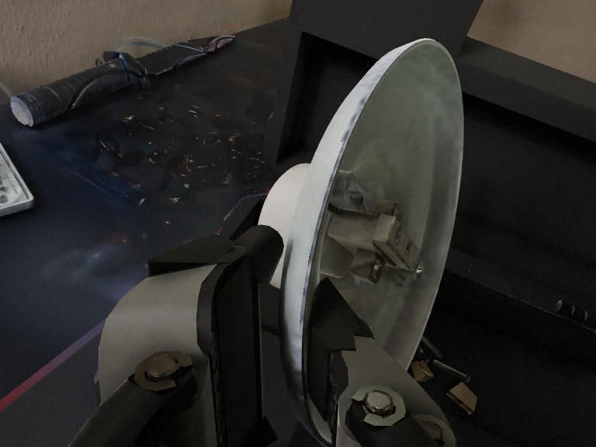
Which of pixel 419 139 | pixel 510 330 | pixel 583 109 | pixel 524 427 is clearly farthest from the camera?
pixel 510 330

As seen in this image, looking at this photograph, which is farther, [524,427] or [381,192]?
[524,427]

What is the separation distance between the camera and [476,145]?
271mm

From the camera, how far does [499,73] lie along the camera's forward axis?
0.216 m

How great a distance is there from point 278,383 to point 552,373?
0.195 metres

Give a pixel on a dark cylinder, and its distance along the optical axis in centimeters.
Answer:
[76, 94], 37.1 centimeters

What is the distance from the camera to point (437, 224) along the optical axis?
0.704ft

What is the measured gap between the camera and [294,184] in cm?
15.8

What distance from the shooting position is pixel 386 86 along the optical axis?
0.460 ft

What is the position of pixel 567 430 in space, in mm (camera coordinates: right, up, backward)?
(161, -123, -261)

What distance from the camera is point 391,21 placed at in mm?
217

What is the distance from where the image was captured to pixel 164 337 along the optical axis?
78 millimetres

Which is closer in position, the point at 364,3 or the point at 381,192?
the point at 381,192

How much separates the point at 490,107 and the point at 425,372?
6.21 inches

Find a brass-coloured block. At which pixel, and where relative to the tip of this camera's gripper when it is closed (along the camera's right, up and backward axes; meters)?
(461, 391), offset (0.098, -0.075, -0.130)

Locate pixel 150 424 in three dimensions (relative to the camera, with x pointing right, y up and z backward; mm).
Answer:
(-21, -29, -62)

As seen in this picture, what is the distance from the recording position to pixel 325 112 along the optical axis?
0.294 meters

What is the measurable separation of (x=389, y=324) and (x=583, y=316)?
0.580ft

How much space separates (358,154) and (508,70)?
12.8 centimetres
